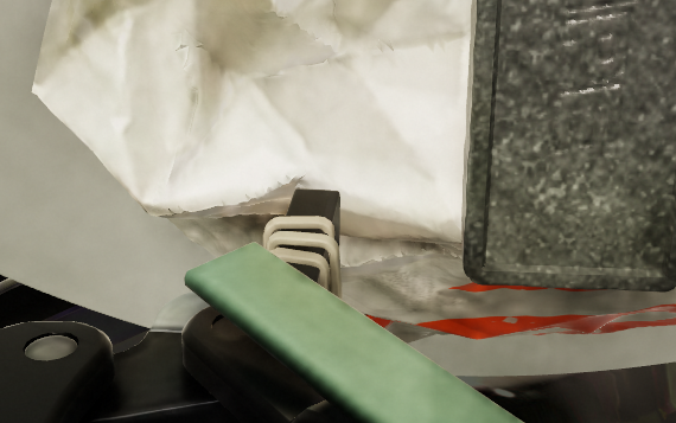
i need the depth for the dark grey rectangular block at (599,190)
21.2 cm
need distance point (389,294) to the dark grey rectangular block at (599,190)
13.6 cm
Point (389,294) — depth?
33.9 cm
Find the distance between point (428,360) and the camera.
9.3 cm
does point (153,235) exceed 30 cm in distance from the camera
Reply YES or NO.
YES
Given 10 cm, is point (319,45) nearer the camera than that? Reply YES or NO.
NO
